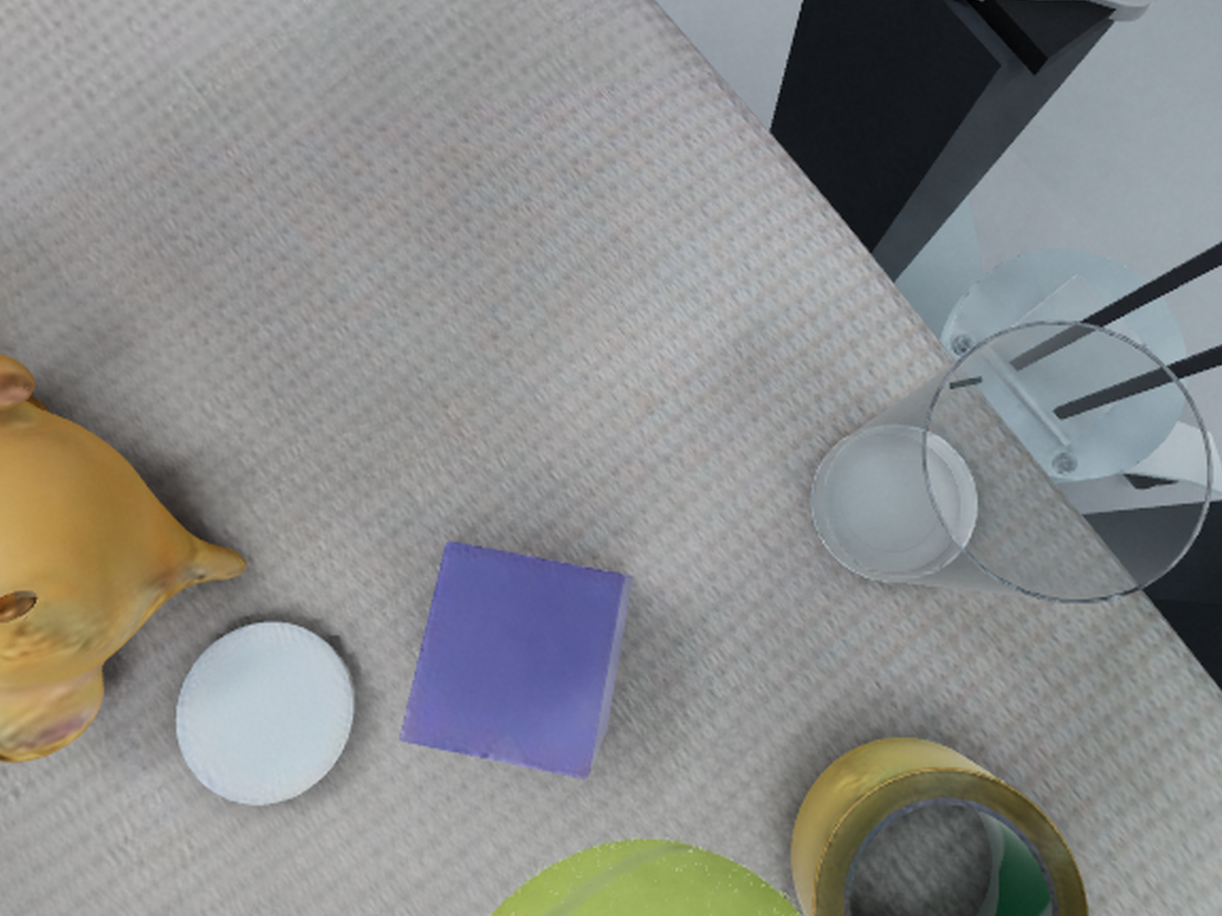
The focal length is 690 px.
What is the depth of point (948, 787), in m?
0.26
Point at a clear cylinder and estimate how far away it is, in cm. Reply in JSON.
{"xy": [1014, 445], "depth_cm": 27.1}
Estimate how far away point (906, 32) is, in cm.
39.9
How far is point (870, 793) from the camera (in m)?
0.26
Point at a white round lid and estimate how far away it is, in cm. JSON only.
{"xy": [236, 725], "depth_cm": 30.0}
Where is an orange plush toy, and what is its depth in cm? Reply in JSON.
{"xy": [15, 564], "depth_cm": 23.3}
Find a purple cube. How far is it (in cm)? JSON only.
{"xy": [536, 702], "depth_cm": 24.7}
